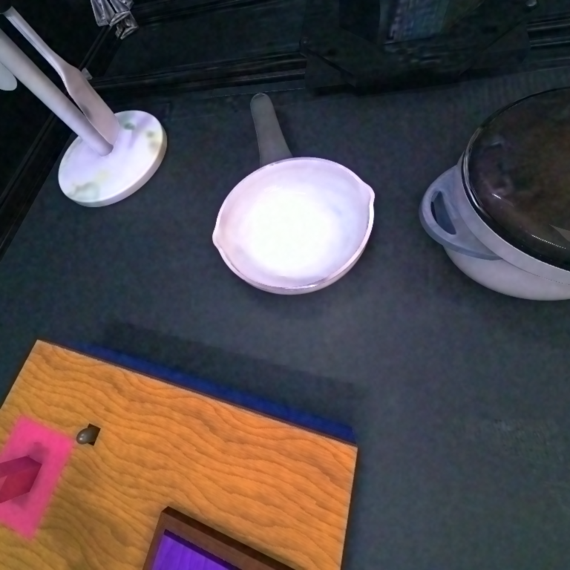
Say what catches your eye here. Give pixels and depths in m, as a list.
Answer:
- turner [104, 122]: 0.244 m
- utensil stand [93, 159]: 0.281 m
- frying pan [261, 220]: 0.219 m
- round cooking pot [509, 269]: 0.134 m

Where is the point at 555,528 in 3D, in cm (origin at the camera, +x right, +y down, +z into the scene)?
(13.8, 12.4, 12.4)

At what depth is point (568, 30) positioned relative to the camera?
8.18 inches

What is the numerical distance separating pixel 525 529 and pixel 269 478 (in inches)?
5.40

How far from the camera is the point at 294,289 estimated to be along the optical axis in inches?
6.23

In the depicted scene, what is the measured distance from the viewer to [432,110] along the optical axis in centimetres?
22.6

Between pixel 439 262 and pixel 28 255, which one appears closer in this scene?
pixel 439 262

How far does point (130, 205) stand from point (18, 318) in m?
0.157

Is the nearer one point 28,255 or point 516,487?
point 516,487

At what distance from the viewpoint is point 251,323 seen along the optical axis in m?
0.192

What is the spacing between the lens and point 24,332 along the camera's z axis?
235mm

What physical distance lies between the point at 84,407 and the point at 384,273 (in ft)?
0.711

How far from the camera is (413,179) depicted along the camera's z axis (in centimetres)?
20.6

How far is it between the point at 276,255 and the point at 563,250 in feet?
0.533

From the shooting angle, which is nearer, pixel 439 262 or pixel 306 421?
pixel 306 421

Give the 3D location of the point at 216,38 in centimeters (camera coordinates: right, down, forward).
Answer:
(-9.7, -34.7, 34.3)

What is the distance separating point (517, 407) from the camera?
0.143 m

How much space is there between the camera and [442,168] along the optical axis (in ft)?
0.670
